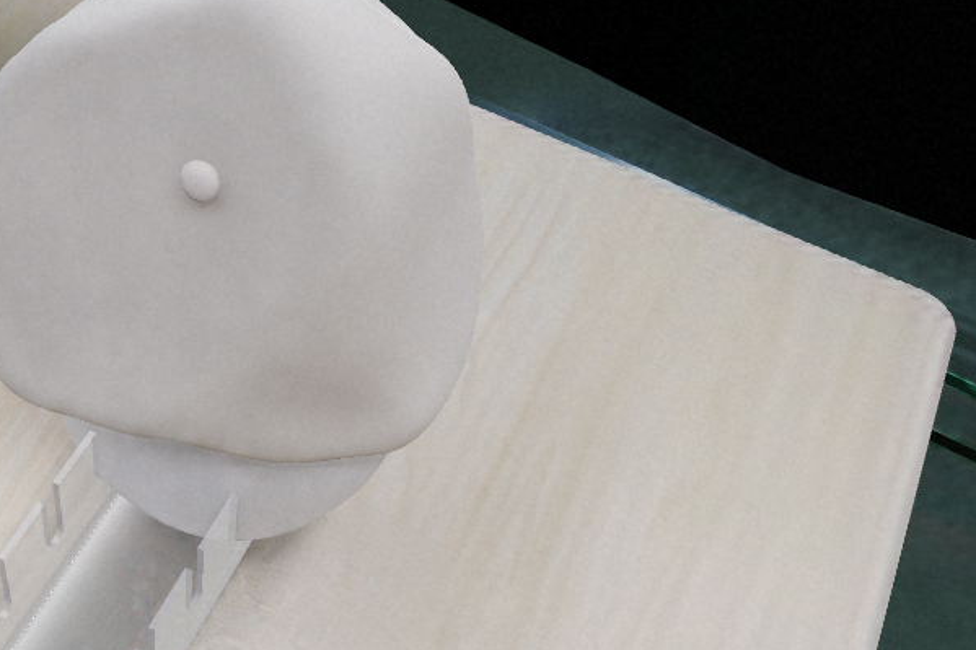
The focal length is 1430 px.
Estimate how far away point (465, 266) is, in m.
0.522
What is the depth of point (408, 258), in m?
0.494
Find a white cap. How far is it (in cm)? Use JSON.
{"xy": [165, 162], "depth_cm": 48.5}
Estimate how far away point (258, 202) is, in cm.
48.0
